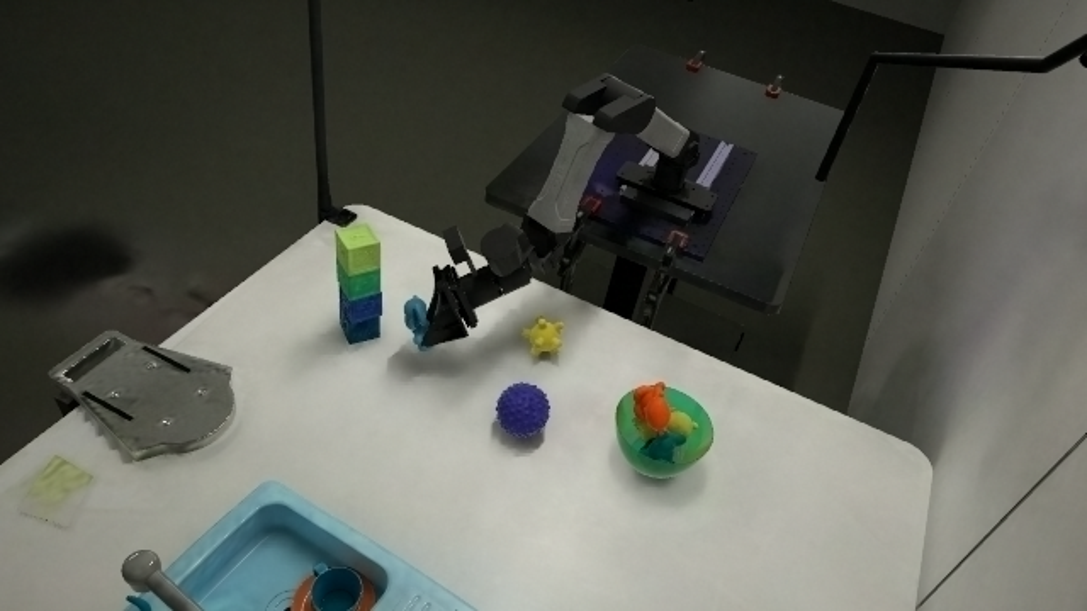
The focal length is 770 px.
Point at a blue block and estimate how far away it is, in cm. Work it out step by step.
Pixel: (374, 309)
Endpoints: (339, 303), (382, 303)
Span in the image = 382 - 339 = 43 px
True span: about 7.2 cm
Depth = focal length * true span / span in the image = 770 * 7.2 / 43 = 128.9 cm
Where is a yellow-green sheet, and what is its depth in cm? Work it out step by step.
Pixel: (53, 487)
Endpoints: (42, 519), (69, 463)
Span in the image = sqrt((69 - 42)^2 + (519 - 463)^2) = 62 px
True span: about 8.5 cm
Depth = focal length * true span / span in the image = 770 * 8.5 / 62 = 105.6 cm
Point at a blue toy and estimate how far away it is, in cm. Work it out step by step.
Pixel: (420, 325)
Endpoints: (412, 298), (422, 351)
Span in the image = sqrt((422 - 412)^2 + (351 - 298)^2) = 54 px
True span: about 9.0 cm
Depth = focal length * true span / span in the image = 770 * 9.0 / 54 = 128.3 cm
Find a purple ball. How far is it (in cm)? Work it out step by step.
Pixel: (522, 414)
Endpoints: (495, 409), (548, 409)
Span in the image = 548 - 495 = 53 px
True span: about 8.1 cm
Depth = focal length * true span / span in the image = 770 * 8.1 / 53 = 117.7 cm
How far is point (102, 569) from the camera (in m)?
0.971
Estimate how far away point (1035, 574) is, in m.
0.811
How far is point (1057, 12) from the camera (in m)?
1.926
